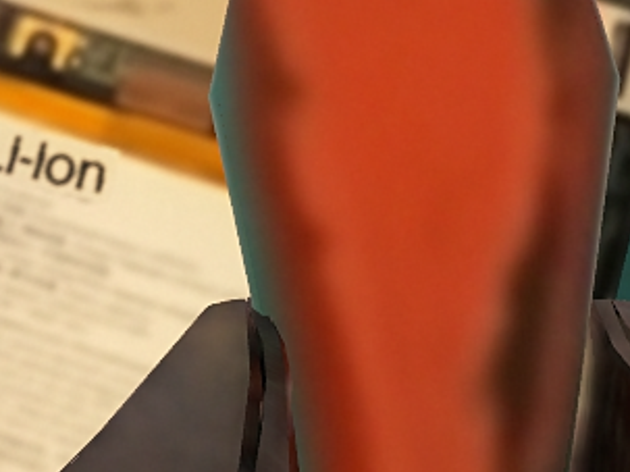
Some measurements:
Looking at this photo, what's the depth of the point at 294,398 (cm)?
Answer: 7.9
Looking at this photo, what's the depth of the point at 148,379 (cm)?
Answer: 6.9
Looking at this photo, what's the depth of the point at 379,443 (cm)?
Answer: 7.7
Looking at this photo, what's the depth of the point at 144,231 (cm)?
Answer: 20.9
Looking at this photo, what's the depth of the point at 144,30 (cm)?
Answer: 21.6
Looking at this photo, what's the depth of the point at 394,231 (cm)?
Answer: 7.9
